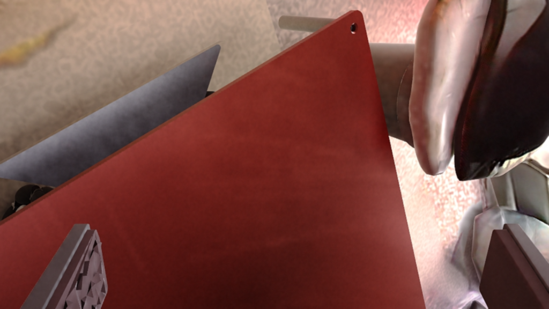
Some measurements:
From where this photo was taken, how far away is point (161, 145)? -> Looking through the camera, point (161, 145) is about 0.513 m away.
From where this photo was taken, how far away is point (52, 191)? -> Looking through the camera, point (52, 191) is about 0.464 m away.
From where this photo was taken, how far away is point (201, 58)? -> Looking through the camera, point (201, 58) is about 0.671 m away.
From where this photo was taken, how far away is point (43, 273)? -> Looking through the camera, point (43, 273) is about 0.110 m away.
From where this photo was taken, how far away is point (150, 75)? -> Looking through the camera, point (150, 75) is about 0.763 m away.
